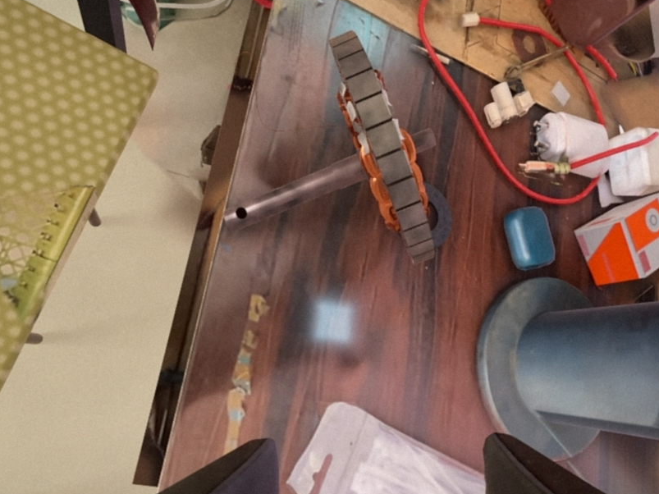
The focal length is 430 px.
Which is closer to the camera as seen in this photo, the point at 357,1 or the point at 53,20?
the point at 357,1

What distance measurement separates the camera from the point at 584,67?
0.43 metres

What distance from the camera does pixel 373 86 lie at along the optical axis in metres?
0.19

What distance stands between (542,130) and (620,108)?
0.437 feet

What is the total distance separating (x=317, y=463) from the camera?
9.94 inches

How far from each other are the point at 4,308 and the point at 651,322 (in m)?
0.57

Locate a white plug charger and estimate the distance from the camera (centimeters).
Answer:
(574,139), 36.3 centimeters

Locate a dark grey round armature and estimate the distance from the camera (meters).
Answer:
(391,147), 0.188 meters

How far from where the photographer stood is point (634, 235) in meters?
0.33

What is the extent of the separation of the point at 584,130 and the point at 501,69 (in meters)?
0.09

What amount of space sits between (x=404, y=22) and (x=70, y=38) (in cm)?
40.9

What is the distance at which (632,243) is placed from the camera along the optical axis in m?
0.33

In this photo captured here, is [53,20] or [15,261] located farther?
[53,20]

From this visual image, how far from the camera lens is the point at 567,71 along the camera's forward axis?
415mm

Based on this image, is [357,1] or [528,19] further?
[528,19]

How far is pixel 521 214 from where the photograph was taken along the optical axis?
0.33 m

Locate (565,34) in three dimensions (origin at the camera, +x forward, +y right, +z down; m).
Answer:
(0.420, 0.235, -0.205)

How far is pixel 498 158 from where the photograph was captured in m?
0.35

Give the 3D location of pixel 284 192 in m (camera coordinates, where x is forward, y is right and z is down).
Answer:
(0.255, -0.023, -0.029)
